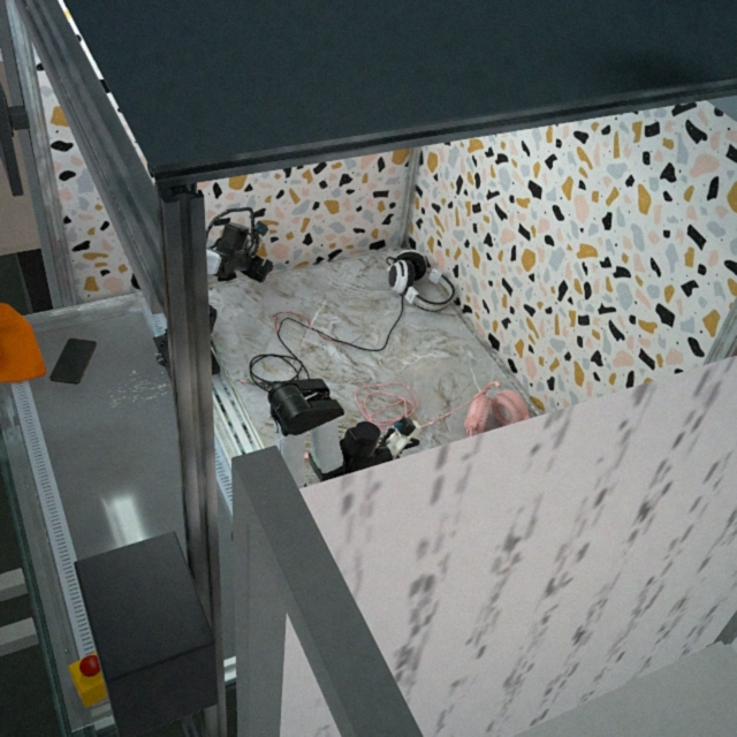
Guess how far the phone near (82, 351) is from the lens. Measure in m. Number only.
2.29

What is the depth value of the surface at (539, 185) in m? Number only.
2.13

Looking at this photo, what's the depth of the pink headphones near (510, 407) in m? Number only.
2.18

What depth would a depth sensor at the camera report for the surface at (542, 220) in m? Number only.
2.15

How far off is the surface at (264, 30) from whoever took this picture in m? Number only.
1.07

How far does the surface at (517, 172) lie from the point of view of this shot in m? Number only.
2.19

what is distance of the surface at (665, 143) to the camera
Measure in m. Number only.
1.73

